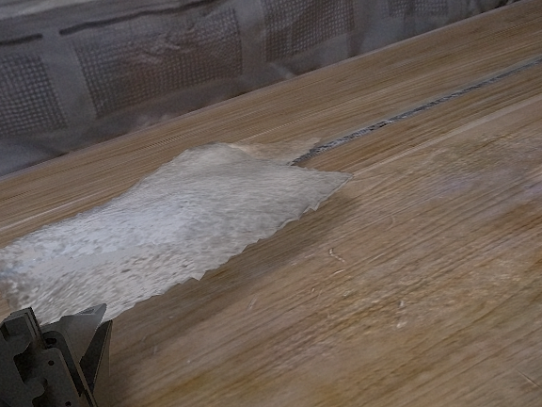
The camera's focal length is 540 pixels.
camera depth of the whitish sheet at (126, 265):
36.5 centimeters.
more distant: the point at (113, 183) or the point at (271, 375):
The point at (113, 183).
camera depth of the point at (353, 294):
34.7 centimeters.
